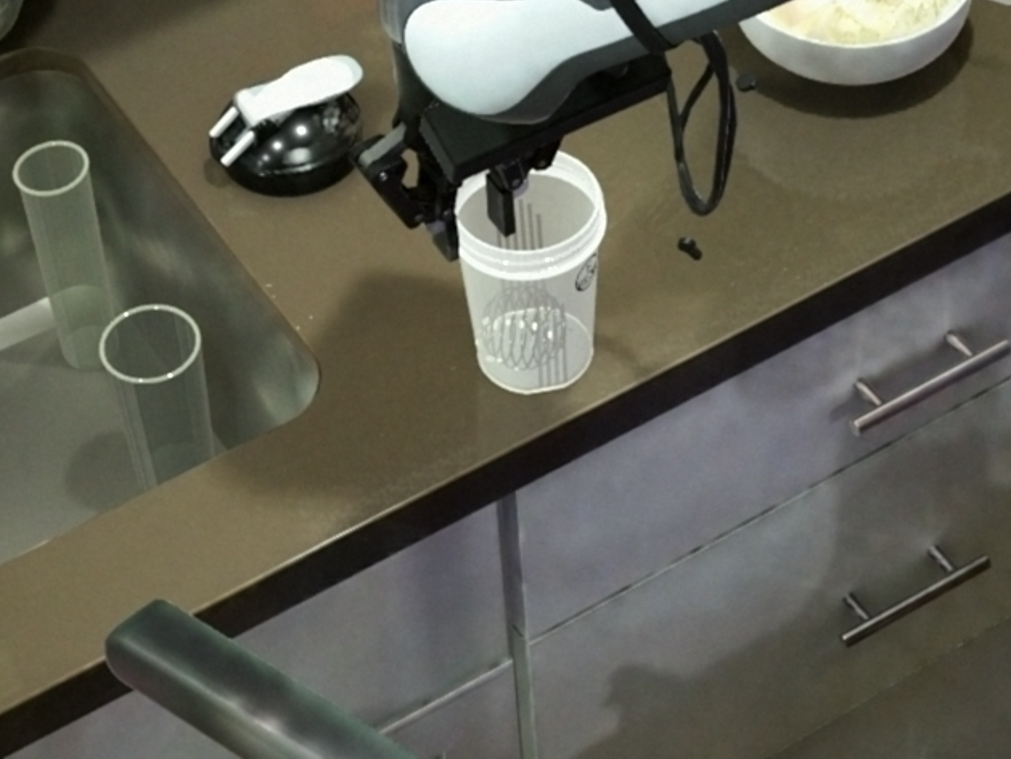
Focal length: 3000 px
width of the black shaker lid at (302, 126) in m? No need to be exact.
Answer:
0.1 meters.
